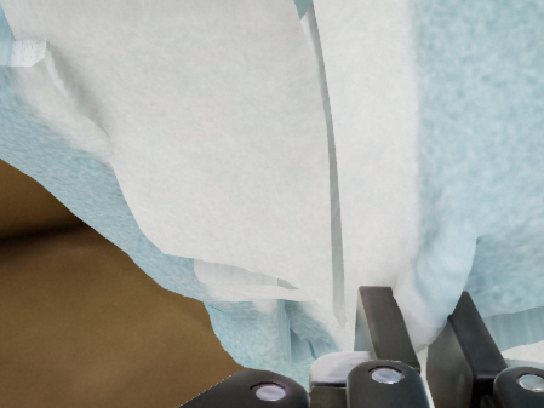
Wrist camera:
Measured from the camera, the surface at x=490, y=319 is 21.1 cm away.
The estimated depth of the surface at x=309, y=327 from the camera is 33.4 cm.
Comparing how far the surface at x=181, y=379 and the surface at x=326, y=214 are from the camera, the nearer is the surface at x=326, y=214.
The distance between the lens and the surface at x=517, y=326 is 21.2 cm.
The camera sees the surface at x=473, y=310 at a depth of 15.8 cm.
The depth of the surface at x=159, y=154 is 20.7 cm.
